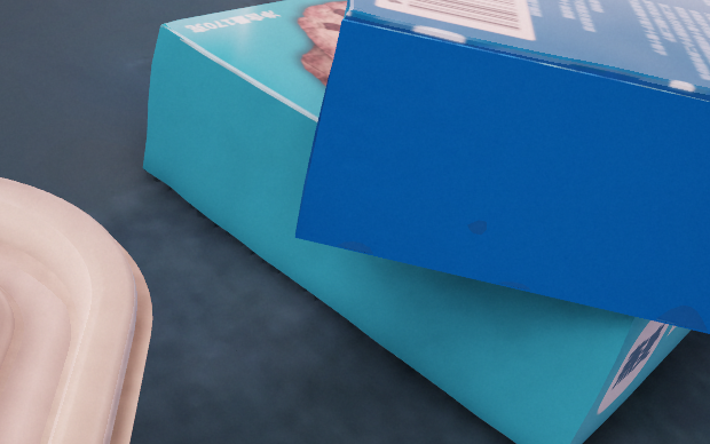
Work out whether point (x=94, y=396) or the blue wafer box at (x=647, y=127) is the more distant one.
The blue wafer box at (x=647, y=127).

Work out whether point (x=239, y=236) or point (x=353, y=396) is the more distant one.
Point (x=239, y=236).

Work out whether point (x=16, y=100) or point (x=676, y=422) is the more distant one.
Point (x=16, y=100).

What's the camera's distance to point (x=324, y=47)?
25.5 centimetres.

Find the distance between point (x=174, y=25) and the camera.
24.5 centimetres.

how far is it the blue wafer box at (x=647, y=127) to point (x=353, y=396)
9.8 centimetres.

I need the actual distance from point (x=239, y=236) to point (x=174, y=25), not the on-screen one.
6.4 centimetres.

